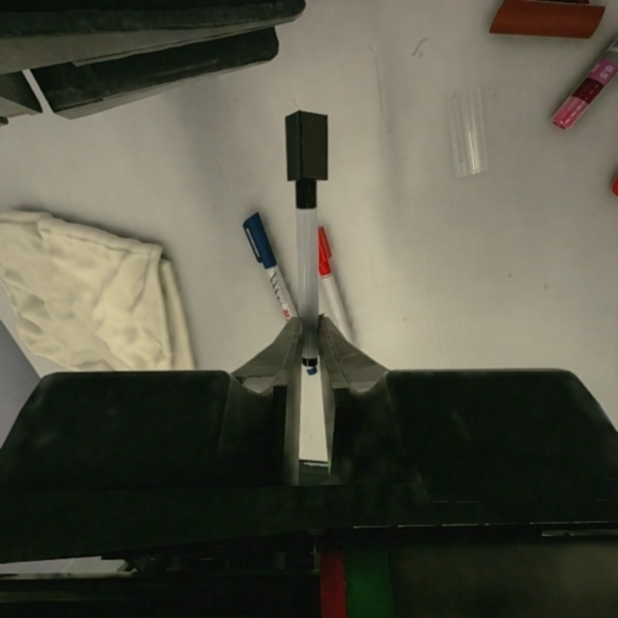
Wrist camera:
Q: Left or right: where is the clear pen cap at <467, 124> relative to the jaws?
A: Relative to the gripper, the clear pen cap at <467, 124> is on the right.
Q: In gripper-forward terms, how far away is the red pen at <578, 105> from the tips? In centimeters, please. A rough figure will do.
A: Ignoring sideways offset, the red pen at <578, 105> is ahead of the fingertips along the gripper's axis by 8 cm.
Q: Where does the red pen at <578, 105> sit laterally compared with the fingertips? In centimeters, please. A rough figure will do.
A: The sideways correction needed to align the end effector with the red pen at <578, 105> is 13 cm right.
